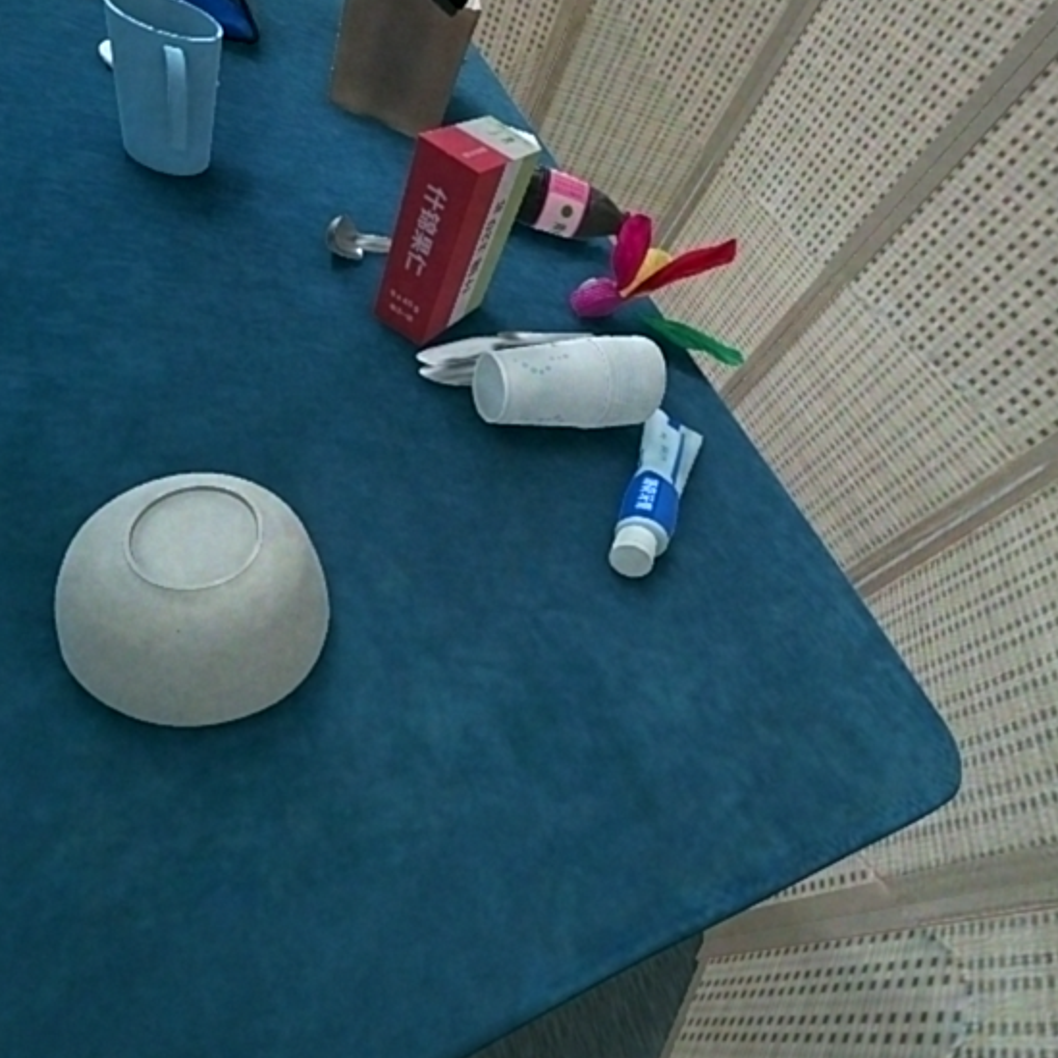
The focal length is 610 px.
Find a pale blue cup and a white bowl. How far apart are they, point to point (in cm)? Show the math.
Pale blue cup: pixel (153, 39), depth: about 44.1 cm
White bowl: pixel (155, 611), depth: about 24.7 cm
Difference across the image: about 39.4 cm
Depth difference = 44.1 - 24.7 = 19.4 cm
Straight-line distance = sqrt(difference across the image^2 + depth difference^2) = sqrt(39.4^2 + 19.4^2) = 43.9 cm
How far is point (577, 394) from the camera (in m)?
0.46
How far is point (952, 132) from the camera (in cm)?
97.0
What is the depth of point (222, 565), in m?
0.26
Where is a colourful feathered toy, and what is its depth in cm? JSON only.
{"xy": [634, 251], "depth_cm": 58.4}
